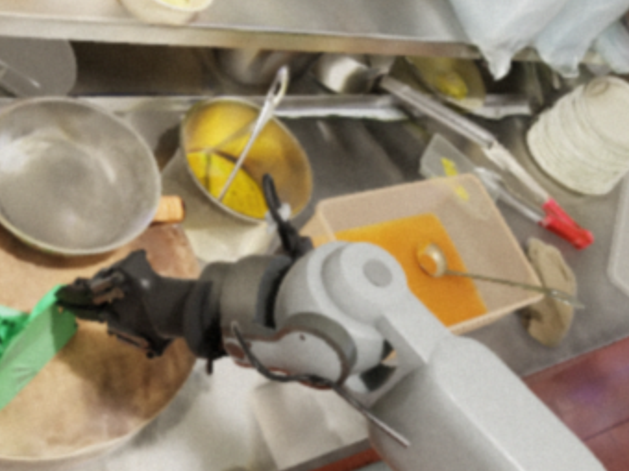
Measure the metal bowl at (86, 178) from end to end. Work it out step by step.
Physical size ≈ 20.1 cm
Opposite edges: (0, 109), (131, 240)
Size in the image = √((131 − 0)² + (240 − 109)²) = 185 px
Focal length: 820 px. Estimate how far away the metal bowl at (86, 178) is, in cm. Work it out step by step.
Distance from the camera = focal length × physical size ÷ size in the image = 820 × 20.1 ÷ 185 = 89.1 cm
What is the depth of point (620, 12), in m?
1.23
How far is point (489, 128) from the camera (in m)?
1.61
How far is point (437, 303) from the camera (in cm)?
130.4
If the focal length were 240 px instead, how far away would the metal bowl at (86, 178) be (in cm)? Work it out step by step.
Distance from the camera = focal length × physical size ÷ size in the image = 240 × 20.1 ÷ 185 = 26.1 cm
